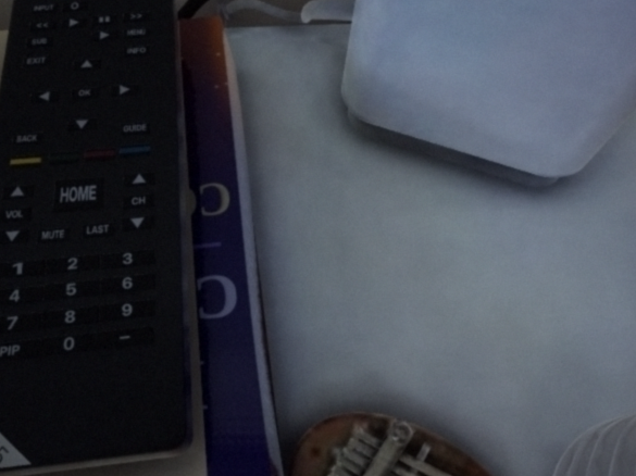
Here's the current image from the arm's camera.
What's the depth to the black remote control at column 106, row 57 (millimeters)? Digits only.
173
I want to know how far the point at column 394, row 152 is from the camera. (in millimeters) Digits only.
232
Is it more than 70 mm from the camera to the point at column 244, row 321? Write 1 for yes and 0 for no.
1
